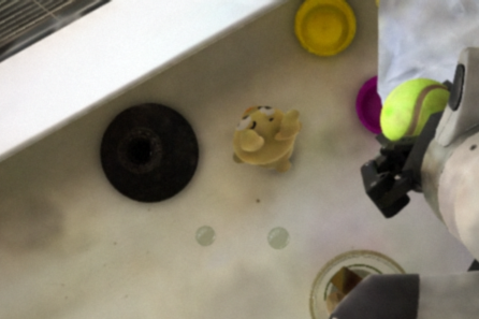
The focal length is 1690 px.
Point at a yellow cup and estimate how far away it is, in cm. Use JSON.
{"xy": [331, 22], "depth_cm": 163.9}
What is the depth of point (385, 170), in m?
1.278
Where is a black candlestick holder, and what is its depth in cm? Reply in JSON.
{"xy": [157, 168], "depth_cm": 162.6}
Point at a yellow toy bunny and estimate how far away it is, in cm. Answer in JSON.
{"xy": [252, 145], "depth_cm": 152.7}
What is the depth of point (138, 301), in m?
1.652
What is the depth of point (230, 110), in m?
1.646
